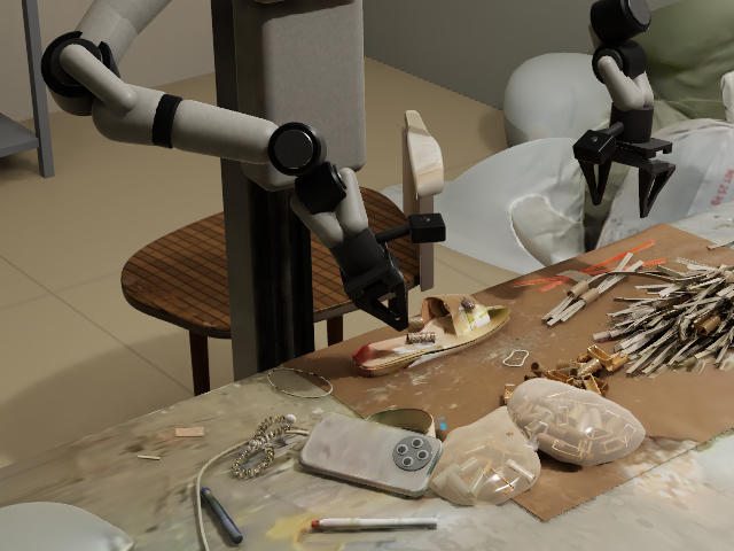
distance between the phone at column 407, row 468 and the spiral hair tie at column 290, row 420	0.17 meters.
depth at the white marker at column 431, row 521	1.88 meters.
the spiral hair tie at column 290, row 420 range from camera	2.04 meters.
